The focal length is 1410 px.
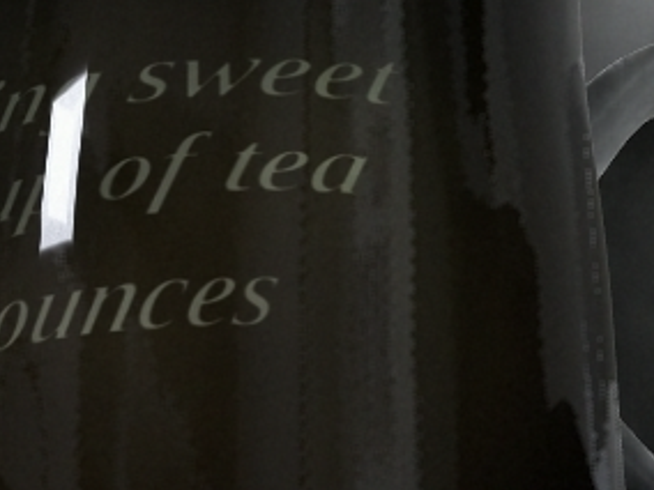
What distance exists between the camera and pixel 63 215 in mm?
134

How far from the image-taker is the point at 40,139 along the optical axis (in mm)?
139

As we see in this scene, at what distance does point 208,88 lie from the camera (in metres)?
0.136

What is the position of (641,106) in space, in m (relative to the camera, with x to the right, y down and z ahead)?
(0.041, -0.018, 0.184)

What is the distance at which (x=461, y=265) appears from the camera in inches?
5.36

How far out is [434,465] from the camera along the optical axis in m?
0.128

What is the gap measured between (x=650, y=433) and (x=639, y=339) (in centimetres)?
1.4

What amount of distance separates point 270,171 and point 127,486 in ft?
0.105

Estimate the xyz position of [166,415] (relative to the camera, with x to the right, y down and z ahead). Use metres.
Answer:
(-0.014, 0.015, 0.125)

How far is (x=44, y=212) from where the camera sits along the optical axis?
13.5 cm

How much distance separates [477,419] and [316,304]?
0.019 meters

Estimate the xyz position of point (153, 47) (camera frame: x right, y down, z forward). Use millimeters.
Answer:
(-17, -20, 138)

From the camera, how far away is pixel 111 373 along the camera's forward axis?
0.418 feet

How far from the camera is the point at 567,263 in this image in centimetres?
14.8

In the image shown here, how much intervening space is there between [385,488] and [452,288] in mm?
21

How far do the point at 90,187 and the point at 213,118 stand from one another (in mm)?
13

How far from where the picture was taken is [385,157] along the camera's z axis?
0.447ft

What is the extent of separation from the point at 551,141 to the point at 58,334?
0.187ft
